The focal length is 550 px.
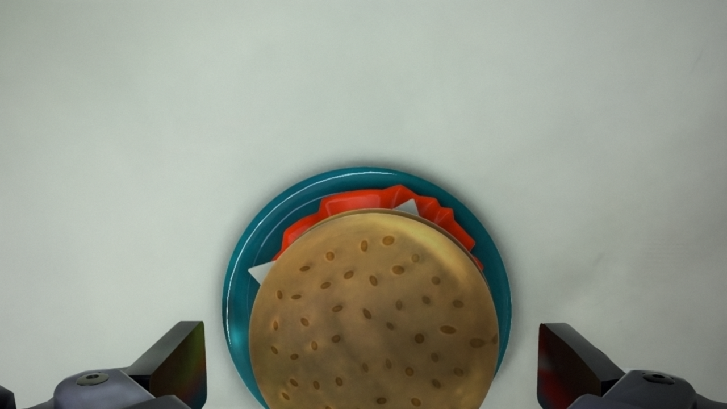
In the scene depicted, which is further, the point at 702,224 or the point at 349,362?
the point at 702,224

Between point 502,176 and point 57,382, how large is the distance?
0.591 ft

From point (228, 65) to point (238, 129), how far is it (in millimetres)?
23

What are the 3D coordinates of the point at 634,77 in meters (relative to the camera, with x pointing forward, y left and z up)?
(0.196, -0.096, 0.045)

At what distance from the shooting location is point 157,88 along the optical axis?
19.6 centimetres

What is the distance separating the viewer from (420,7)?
0.637 feet

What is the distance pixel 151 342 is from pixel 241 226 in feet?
0.180

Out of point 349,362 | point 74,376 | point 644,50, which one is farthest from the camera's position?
point 644,50

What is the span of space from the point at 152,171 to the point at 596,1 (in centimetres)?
16.8

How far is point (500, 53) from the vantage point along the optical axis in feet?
0.641

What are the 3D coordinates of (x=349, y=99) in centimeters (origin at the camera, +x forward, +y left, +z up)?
(19.7, 0.5, 3.7)

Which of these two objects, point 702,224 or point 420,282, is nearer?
point 420,282

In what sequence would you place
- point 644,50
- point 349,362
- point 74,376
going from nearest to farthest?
point 74,376 → point 349,362 → point 644,50

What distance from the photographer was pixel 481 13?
19.4 centimetres

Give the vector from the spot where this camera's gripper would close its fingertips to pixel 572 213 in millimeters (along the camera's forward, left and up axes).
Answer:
(43, -73, 36)

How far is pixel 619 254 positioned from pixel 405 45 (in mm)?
108

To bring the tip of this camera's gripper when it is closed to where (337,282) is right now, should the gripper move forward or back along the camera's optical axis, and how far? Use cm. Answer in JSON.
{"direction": "back", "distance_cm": 2.4}

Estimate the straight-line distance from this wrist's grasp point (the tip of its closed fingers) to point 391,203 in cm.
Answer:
4.7

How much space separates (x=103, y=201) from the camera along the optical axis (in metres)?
0.200

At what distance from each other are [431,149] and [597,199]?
0.205ft

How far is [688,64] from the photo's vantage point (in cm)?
19.5

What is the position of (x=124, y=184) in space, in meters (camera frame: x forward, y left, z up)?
(0.199, 0.086, 0.007)

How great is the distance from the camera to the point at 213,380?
0.205 m

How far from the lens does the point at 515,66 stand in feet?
0.642

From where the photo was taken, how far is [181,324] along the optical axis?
137 mm

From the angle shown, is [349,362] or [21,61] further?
[21,61]

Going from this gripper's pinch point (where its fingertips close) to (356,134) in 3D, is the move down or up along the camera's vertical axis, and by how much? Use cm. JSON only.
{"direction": "up", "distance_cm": 6.4}
